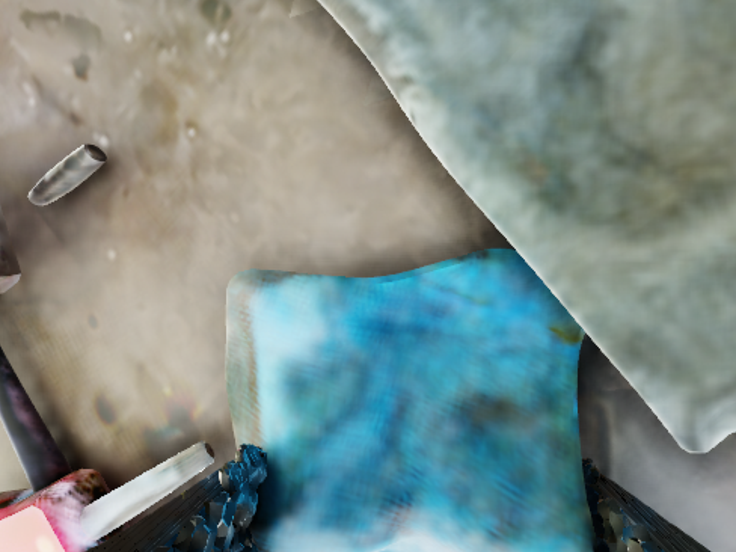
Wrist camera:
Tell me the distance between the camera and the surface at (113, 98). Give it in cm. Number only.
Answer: 12.4
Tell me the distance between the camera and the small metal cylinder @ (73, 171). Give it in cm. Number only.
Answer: 12.2
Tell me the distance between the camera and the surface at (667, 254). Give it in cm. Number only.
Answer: 5.8
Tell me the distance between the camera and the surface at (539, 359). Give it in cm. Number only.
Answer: 9.0
